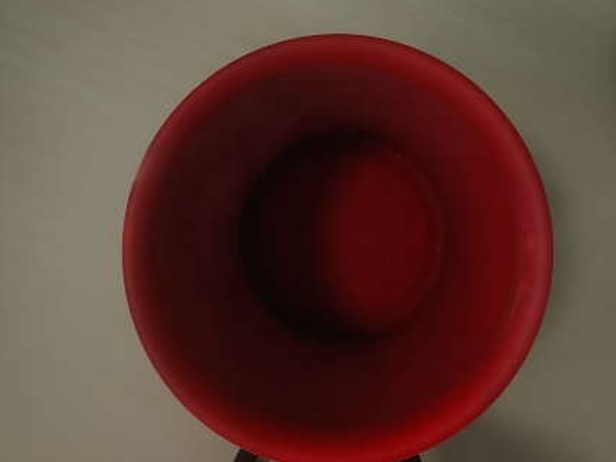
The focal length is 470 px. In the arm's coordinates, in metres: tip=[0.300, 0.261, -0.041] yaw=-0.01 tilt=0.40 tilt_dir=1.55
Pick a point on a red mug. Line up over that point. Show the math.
Red mug: at (329, 241)
Going straight down, the gripper lands at: (333, 409)
Error right in the image ≈ -0.003 m
Error up in the image ≈ 0.053 m
Image right, in the arm's axes = (cos(yaw), sin(yaw)) = (cos(-0.01), sin(-0.01)) = (1.000, -0.010)
Image up, in the arm's axes = (-sin(yaw), cos(yaw)) = (0.010, 1.000)
Move = error right × image right + error up × image up = -0.003 × (1.000, -0.010) + 0.053 × (0.010, 1.000) = (-0.002, 0.053) m
Target = tip + move = (0.300, 0.261) + (-0.002, 0.053) = (0.298, 0.314) m
Length of the move = √((-0.002)² + 0.053²) = 0.053 m
Already lined up (within 0.02 m)? 0.053 ≥ 0.02, so no
